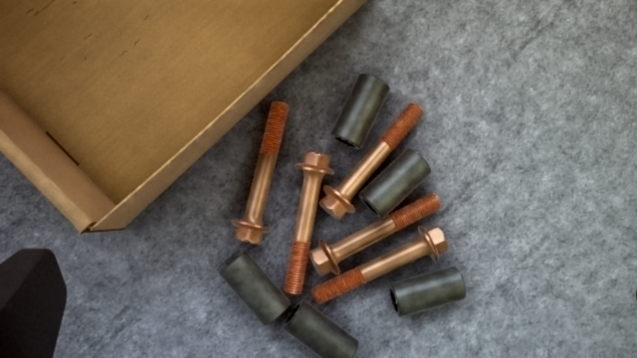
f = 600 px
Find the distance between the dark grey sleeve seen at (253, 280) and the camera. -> 29.4 cm.
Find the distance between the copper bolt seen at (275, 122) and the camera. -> 30.5 cm.
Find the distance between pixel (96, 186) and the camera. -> 30.2 cm.
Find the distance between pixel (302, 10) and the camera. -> 31.7 cm.
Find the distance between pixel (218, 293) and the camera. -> 31.1 cm.
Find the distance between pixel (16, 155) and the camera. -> 24.0 cm.
